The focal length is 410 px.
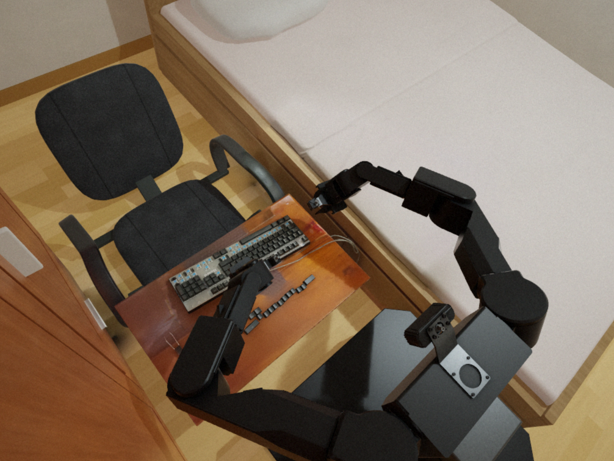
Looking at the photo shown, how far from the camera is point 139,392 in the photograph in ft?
3.482

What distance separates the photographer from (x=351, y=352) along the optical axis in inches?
49.35

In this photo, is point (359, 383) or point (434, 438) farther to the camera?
point (359, 383)

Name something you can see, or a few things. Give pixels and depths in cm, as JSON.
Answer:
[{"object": "black chair armrest", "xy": [219, 149], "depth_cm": 168.8}, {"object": "keyboard", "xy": [216, 282], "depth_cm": 122.4}]

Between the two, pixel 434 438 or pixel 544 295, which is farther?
pixel 544 295

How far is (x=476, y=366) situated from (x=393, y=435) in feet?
0.628

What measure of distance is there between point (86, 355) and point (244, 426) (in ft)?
0.937

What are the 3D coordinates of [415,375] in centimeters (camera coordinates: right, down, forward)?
(19.0, 25.3, 71.1)

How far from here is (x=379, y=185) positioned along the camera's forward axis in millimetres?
1127

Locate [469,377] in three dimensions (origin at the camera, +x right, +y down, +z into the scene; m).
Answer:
(0.279, 0.252, 0.701)

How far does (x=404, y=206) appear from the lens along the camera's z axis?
3.698 feet

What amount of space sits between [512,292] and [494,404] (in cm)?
22.2

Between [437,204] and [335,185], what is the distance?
29.2cm

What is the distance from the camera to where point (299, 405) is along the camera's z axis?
715 mm

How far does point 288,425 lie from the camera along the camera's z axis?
0.693 meters

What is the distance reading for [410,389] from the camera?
67.8cm

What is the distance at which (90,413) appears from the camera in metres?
0.448
